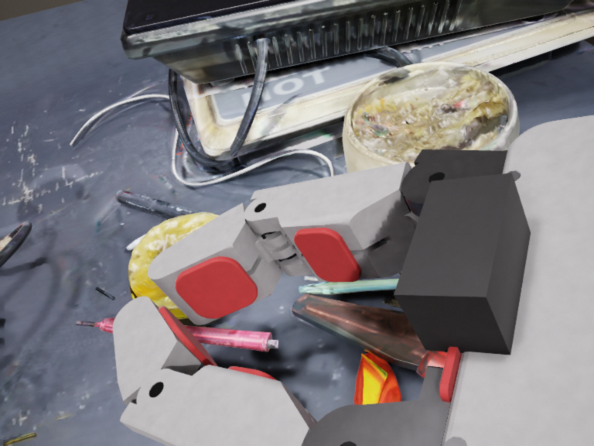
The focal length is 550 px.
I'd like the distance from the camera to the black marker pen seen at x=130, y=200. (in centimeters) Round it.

Somewhere near 39 cm.

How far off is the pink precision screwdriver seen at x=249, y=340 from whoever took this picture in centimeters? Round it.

Close to 24 cm.

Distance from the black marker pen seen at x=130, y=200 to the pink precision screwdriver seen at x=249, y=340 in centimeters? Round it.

Somewhere around 19 cm.

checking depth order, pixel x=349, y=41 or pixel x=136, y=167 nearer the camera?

The closer one is pixel x=349, y=41.

